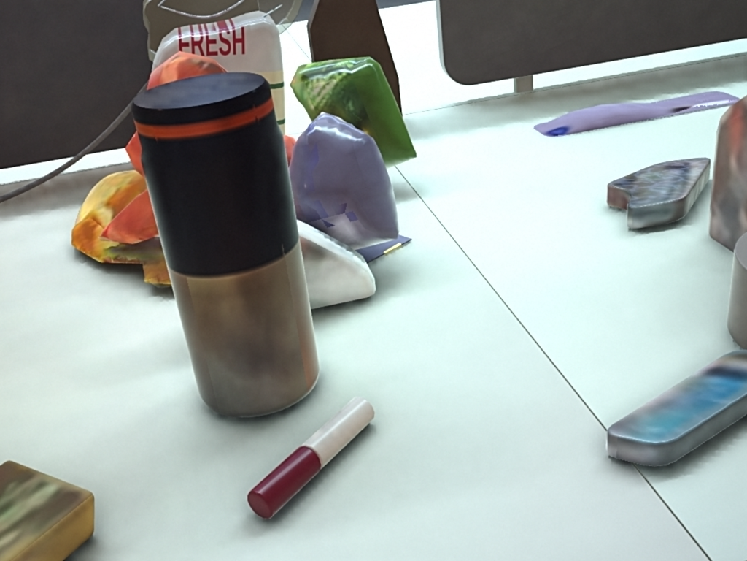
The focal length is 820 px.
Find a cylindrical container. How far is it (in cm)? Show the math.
Location: (208, 256)
Endpoints: (194, 76), (277, 411)
Span in the image = sqrt((277 - 194)^2 + (411 - 76)^2) = 345 px
Actual span: about 18.3 cm
Depth = focal length * actual span / span in the image = 820 * 18.3 / 345 = 43.5 cm
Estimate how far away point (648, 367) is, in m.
0.46
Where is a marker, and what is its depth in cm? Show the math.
Location: (321, 443)
Endpoints: (301, 446), (322, 468)
Span in the image = sqrt((322 - 301)^2 + (468 - 446)^2) = 30 px
Actual span: about 1.5 cm
Depth = focal length * actual span / span in the image = 820 * 1.5 / 30 = 41.0 cm
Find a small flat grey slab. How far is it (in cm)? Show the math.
Location: (667, 191)
Endpoints: (607, 204), (705, 184)
Span in the image = sqrt((705 - 607)^2 + (204 - 184)^2) = 100 px
Actual span: about 8.1 cm
Depth = focal length * actual span / span in the image = 820 * 8.1 / 100 = 66.4 cm
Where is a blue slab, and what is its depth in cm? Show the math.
Location: (663, 439)
Endpoints: (669, 388), (703, 443)
Span in the image = sqrt((703 - 669)^2 + (443 - 388)^2) = 65 px
Actual span: about 3.2 cm
Depth = focal length * actual span / span in the image = 820 * 3.2 / 65 = 40.4 cm
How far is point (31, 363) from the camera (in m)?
0.54
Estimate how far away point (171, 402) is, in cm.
48.3
